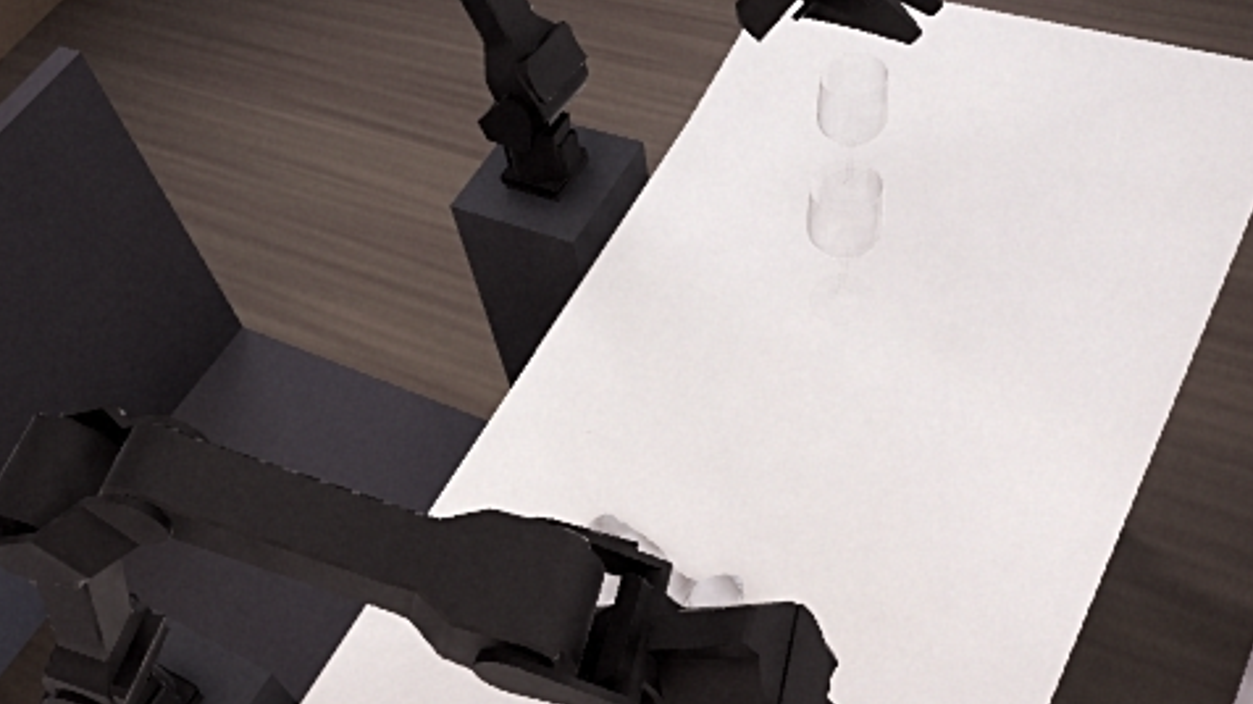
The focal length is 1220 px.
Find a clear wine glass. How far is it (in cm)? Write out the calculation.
Location: (852, 74)
Edges: (817, 106), (887, 106)
Apparent size = 887 - 817 = 70 px
Real size ≈ 5.5 cm
Depth = focal length * real size / apparent size = 1220 * 5.5 / 70 = 95.9 cm
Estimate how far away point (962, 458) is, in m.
0.924
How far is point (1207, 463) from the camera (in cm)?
165.7
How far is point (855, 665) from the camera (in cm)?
85.4
